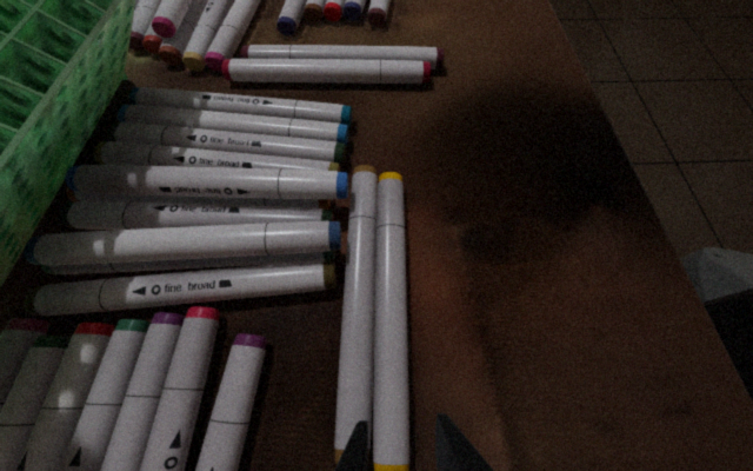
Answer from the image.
Relative to where the hand is now, is the spot at <167, 104> left or right?
Answer:
I'd say left.
Is the spot at <300, 197> less than 180 millimetres from the gripper's fingertips?
Answer:
yes
The spot at <167, 104>: still ahead of the fingertips after they advance 76 millimetres in the direction they face?
Answer:
yes
Tool tip moves 78 millimetres along its heading. Still short of the spot at <101, 372> afterwards?
Answer:
no
Does reaching the spot at <101, 372> mean moving the hand left or right?
Answer:
The spot at <101, 372>? left.
